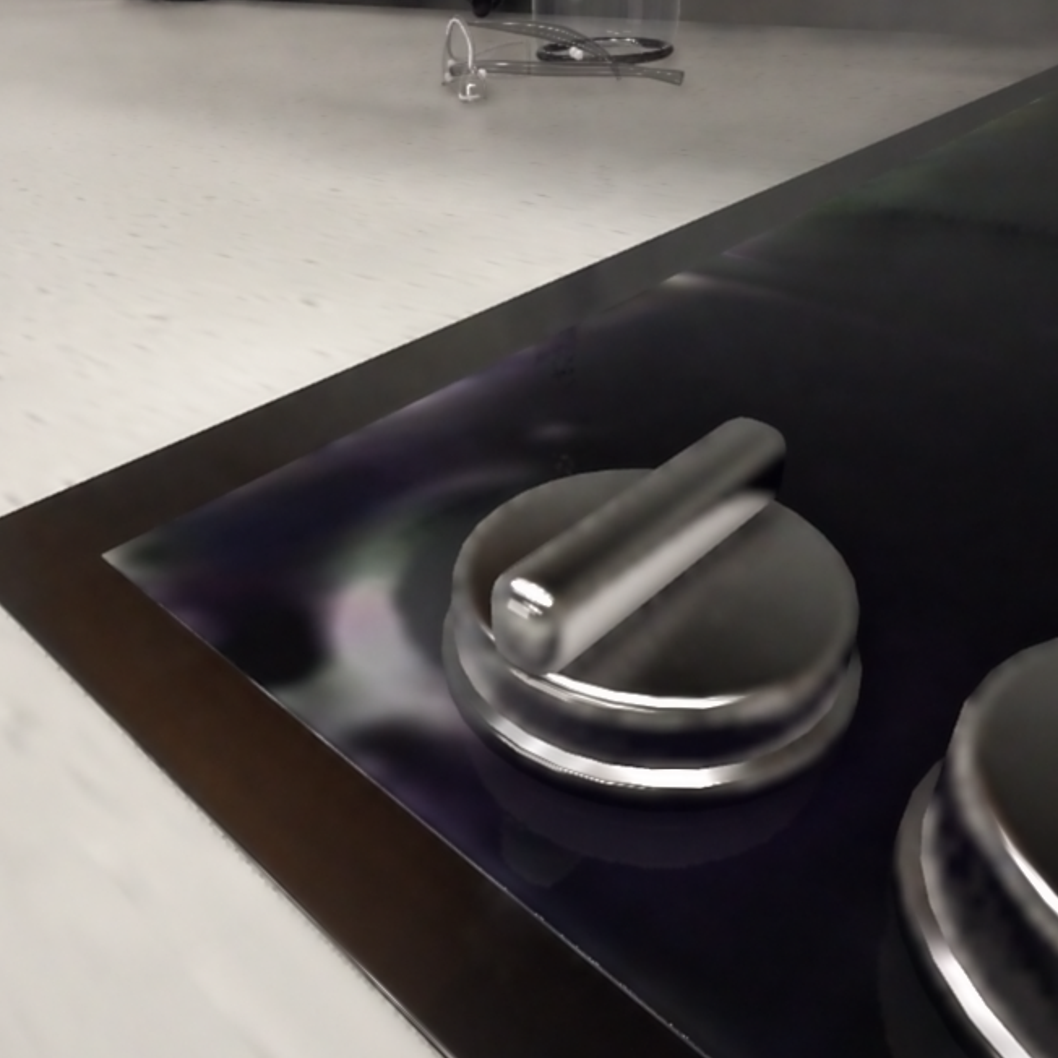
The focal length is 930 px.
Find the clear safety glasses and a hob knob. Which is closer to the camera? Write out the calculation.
Clear safety glasses: at (460, 77), depth ~ 40.9 cm
Hob knob: at (648, 701), depth ~ 8.0 cm
Compare the depths: 8.0 < 40.9
Closer to the camera: hob knob
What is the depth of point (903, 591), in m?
0.108
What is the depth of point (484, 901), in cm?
7.8
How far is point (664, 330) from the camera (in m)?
0.175
